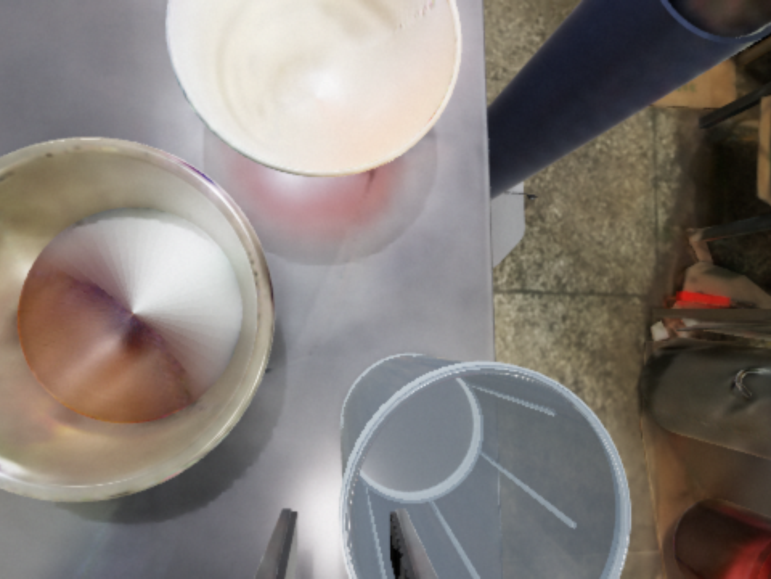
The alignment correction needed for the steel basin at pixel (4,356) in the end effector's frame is 251 millimetres to the left and 69 millimetres up.
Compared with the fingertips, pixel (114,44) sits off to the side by 206 millimetres to the left.
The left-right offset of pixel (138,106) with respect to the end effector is 183 millimetres to the left.
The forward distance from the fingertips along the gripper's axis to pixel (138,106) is 139 millimetres.
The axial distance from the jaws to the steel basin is 95 millimetres.
